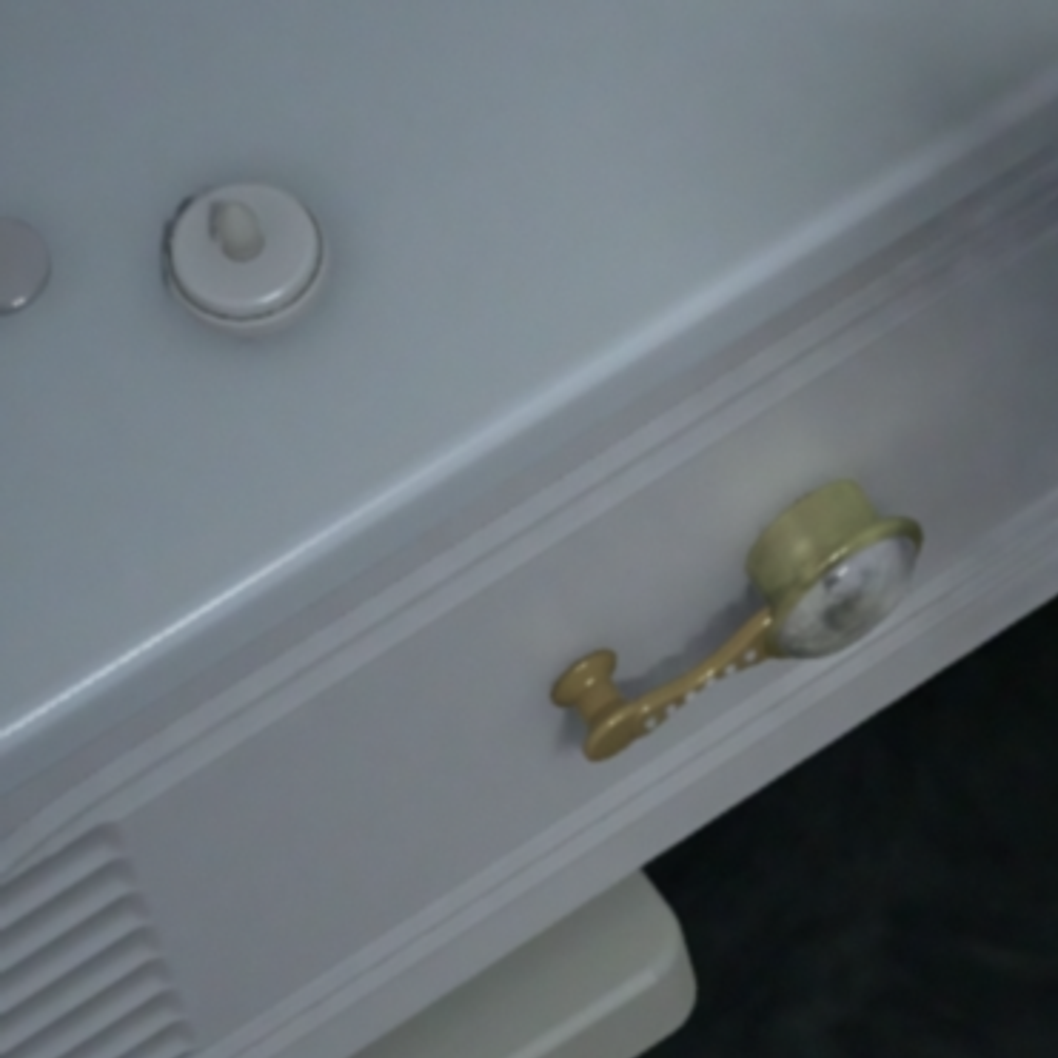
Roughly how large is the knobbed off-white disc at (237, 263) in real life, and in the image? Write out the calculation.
Physical size ≈ 3.0 cm
Opposite edges: (174, 295), (318, 223)
Size in the image = √((318 − 174)² + (295 − 223)²) = 161 px
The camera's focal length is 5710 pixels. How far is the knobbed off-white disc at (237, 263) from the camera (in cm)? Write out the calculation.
Distance from the camera = focal length × physical size / size in the image = 5710 × 3.0 / 161 = 106.4 cm
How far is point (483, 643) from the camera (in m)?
1.191
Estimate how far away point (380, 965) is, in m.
1.300
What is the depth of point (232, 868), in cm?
120.2
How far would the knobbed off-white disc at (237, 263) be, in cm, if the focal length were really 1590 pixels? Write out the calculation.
Distance from the camera = focal length × physical size / size in the image = 1590 × 3.0 / 161 = 29.6 cm
